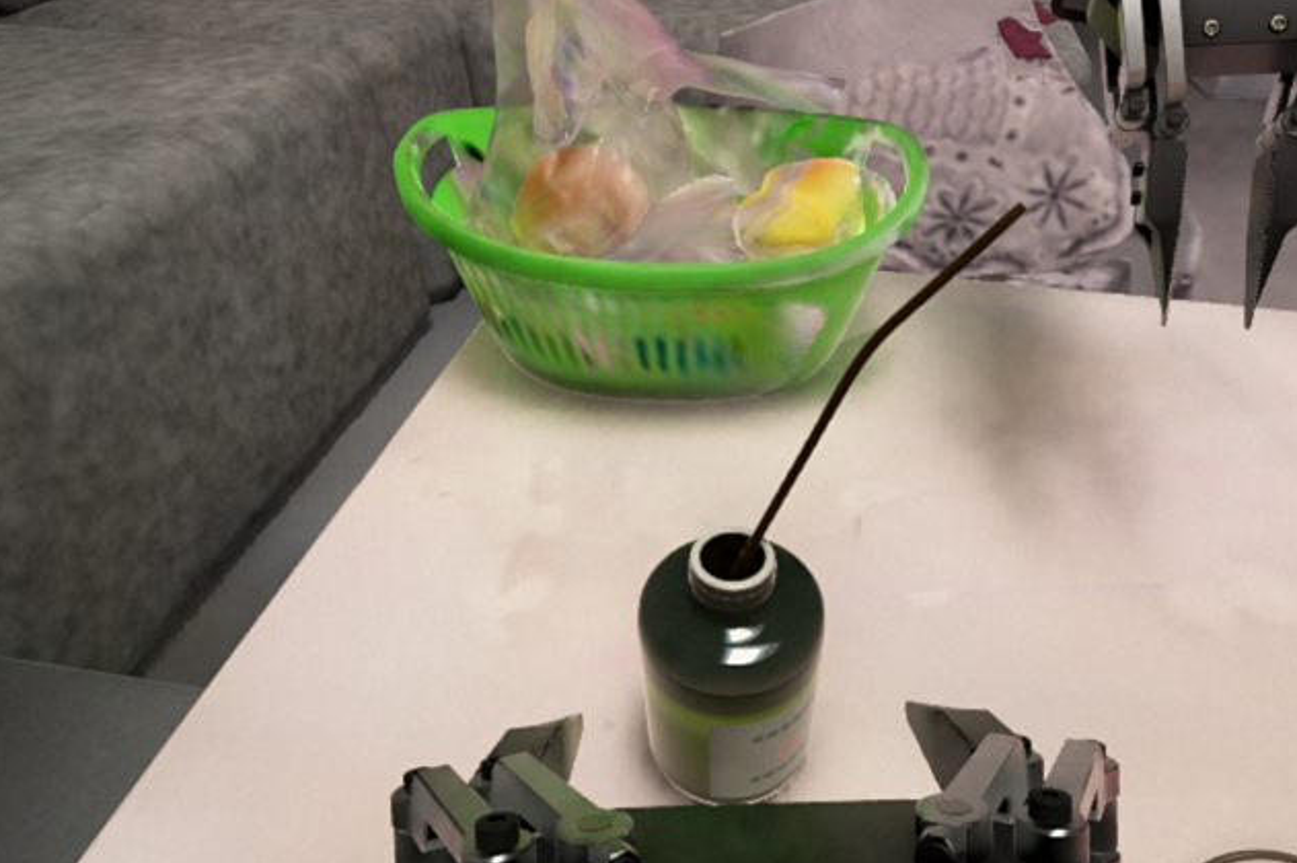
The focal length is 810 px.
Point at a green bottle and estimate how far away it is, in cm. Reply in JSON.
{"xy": [747, 738], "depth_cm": 25.0}
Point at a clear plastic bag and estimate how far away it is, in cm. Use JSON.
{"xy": [574, 54], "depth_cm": 30.6}
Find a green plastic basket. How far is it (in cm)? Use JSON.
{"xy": [646, 309], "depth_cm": 39.2}
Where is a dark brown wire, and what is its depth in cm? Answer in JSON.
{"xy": [786, 490], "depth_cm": 22.9}
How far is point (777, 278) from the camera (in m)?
0.373
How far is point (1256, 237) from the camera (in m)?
0.277
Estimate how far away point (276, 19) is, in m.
1.149
